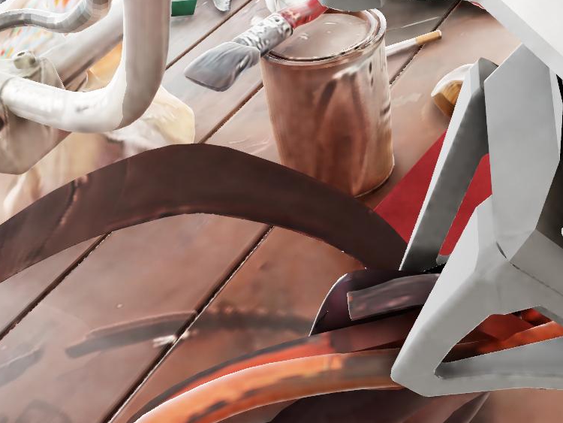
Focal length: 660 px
What's the z-distance of the grass trimmer at (16, 114) from the camera? No need to be exact. Say it as you would aloud.

Fourteen inches

Please report how much more distance separates the camera from the paint brush at (263, 37) than from point (460, 392). No need to be exact. Say it as you would aloud.

Eight inches

point (313, 47) vs point (327, 216), which is further away

Point (313, 47)

Depth check: is point (187, 216) in front of point (62, 331) from the camera's point of view? True or false?

False

